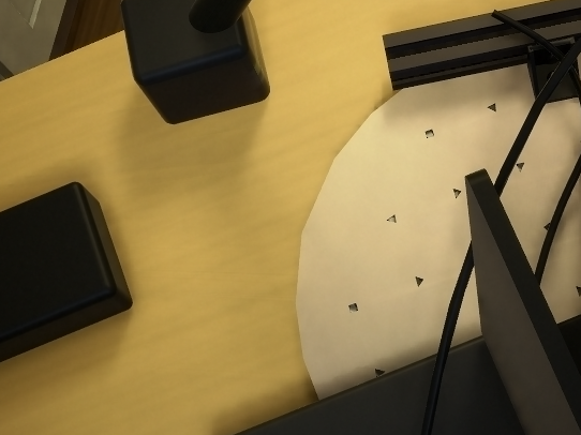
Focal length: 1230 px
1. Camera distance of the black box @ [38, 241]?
Somewhere near 27.9 inches.
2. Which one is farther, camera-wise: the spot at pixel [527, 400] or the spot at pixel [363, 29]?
The spot at pixel [363, 29], I'd say.
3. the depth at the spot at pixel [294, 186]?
Estimated at 29.1 inches.
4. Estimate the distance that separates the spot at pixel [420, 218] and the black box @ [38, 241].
roughly 8.7 inches
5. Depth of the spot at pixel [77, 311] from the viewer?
Maybe 27.5 inches.
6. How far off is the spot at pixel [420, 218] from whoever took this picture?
The spot at pixel [420, 218] sits about 27.9 inches away.
